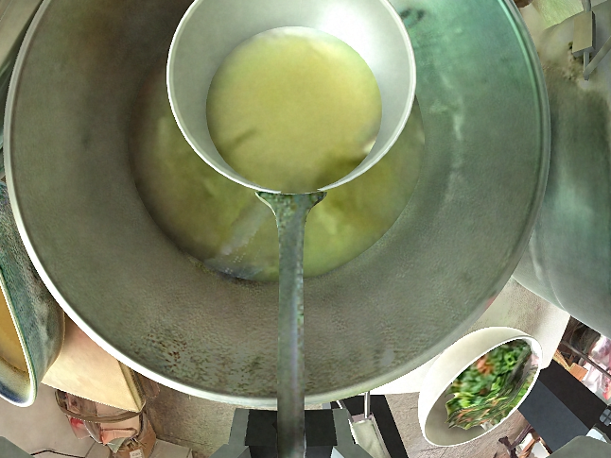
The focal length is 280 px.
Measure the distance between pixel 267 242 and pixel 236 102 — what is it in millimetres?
112

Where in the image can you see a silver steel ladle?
(288,120)

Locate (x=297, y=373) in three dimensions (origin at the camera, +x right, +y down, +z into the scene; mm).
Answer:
(-2, 47, 84)

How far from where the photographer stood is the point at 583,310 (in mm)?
122

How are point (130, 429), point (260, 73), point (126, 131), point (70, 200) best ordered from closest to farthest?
point (260, 73) → point (70, 200) → point (126, 131) → point (130, 429)

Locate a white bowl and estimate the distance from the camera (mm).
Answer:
[453,417], 214 mm

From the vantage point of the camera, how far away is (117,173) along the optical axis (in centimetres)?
17.7

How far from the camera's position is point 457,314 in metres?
0.14

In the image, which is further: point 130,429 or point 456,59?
point 130,429

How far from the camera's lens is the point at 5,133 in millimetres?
96

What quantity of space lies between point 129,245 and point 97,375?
0.563 feet

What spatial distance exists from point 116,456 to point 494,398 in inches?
55.41

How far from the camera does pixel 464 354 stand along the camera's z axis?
195 mm

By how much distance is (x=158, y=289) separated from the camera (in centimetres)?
17.9

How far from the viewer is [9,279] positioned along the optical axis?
11.7 centimetres

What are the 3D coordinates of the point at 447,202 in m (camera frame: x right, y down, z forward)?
(0.098, -0.018, 0.177)

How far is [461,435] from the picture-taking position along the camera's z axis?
218mm

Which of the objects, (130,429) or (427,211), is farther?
(130,429)

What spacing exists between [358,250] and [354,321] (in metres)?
0.05
